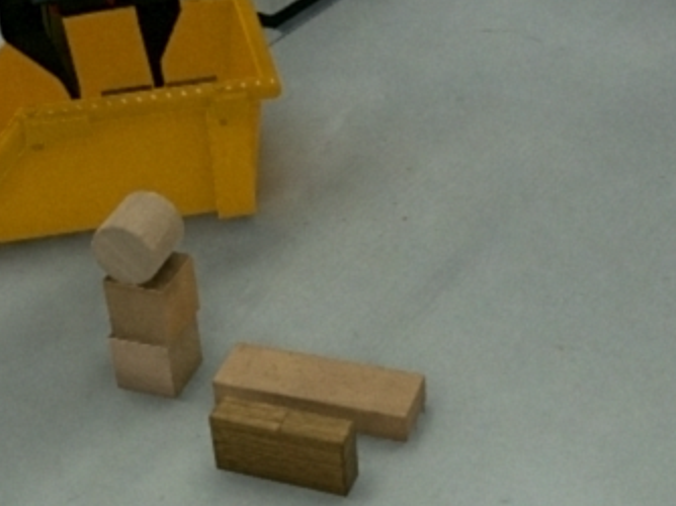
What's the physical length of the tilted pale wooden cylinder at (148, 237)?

Approximately 4.1 centimetres.

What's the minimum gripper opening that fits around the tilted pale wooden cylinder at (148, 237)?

Roughly 2.9 centimetres.

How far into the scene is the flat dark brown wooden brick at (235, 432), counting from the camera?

Its depth is about 56.5 centimetres.

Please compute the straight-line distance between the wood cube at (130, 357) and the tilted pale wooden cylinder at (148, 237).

approx 6.6 centimetres

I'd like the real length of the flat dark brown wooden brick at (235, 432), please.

About 6.3 centimetres, I think.

